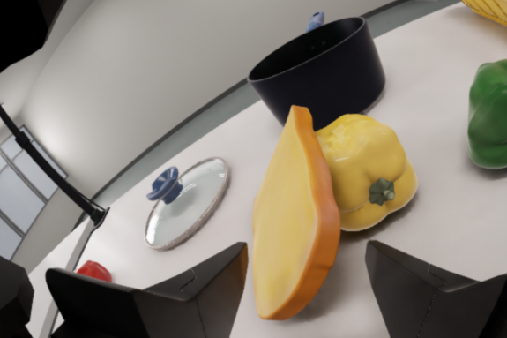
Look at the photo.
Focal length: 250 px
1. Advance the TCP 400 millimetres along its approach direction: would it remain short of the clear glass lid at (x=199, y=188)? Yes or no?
no
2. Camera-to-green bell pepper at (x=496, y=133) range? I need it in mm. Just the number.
113
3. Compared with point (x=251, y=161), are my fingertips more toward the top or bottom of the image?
bottom
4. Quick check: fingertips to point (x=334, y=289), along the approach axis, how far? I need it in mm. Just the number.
36
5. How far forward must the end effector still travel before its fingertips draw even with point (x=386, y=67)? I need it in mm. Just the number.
261
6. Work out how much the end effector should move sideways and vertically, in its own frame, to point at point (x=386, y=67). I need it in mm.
right 134 / up 140
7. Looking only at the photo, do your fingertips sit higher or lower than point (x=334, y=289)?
higher
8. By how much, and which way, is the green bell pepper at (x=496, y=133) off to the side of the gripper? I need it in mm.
right 120
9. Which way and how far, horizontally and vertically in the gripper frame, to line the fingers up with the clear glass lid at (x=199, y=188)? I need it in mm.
left 125 / down 29
